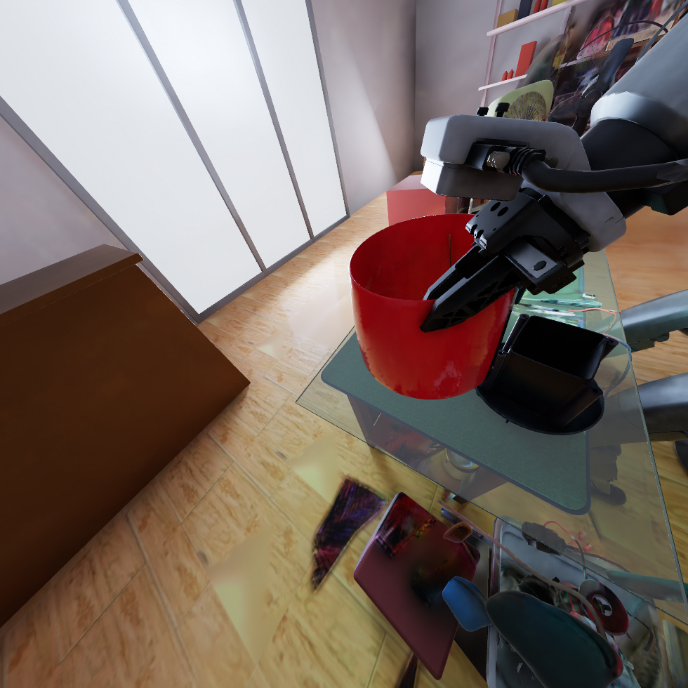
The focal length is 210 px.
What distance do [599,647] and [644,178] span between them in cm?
77.0

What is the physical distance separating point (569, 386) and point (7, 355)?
57.56 inches

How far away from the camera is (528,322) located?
360mm

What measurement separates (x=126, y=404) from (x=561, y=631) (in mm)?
1537

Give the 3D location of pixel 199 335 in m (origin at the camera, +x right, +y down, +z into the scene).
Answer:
(-0.741, -0.056, 1.162)

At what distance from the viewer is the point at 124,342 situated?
943 mm

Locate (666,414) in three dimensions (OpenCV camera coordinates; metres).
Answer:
(0.618, 0.129, 0.378)

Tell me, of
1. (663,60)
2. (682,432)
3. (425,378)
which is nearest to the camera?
(663,60)

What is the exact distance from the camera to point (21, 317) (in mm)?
732

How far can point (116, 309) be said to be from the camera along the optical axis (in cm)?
89.0

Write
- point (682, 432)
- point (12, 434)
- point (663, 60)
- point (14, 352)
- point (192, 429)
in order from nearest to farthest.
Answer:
1. point (663, 60)
2. point (682, 432)
3. point (14, 352)
4. point (12, 434)
5. point (192, 429)

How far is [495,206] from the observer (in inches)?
4.94

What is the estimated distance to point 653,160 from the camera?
3.27 inches

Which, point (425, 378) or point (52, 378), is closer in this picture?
point (425, 378)

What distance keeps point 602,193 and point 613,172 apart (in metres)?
0.052

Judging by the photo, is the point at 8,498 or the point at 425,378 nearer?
the point at 425,378

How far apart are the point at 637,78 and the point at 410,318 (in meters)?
0.150

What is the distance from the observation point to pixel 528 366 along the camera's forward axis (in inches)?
12.25

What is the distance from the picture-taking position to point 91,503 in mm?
1047

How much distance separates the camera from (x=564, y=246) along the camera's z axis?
10.6 centimetres

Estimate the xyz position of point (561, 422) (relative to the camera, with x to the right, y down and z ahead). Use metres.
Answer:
(0.346, 0.119, 0.320)

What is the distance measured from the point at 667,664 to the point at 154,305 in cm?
175.9

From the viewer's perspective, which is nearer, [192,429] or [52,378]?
[52,378]
